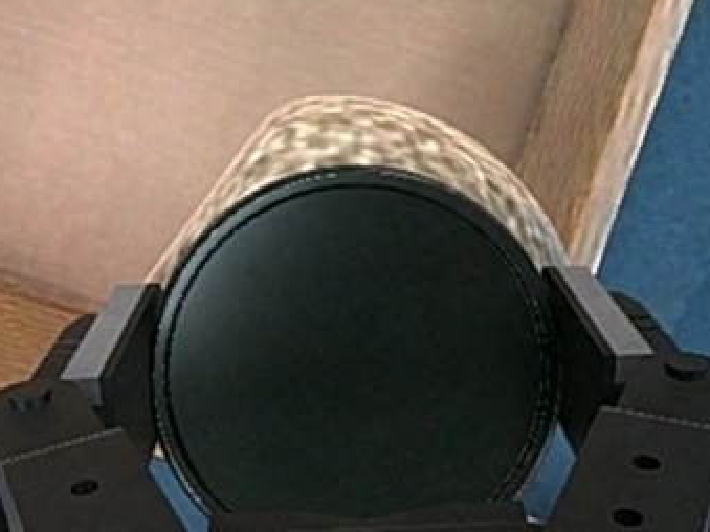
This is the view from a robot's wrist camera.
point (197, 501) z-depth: 14.2 cm
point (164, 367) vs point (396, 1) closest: Point (164, 367)
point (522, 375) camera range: 14.3 cm
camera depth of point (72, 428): 10.3 cm
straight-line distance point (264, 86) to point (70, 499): 29.7 cm
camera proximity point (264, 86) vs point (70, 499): Point (70, 499)
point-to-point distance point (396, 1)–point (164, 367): 25.6 cm
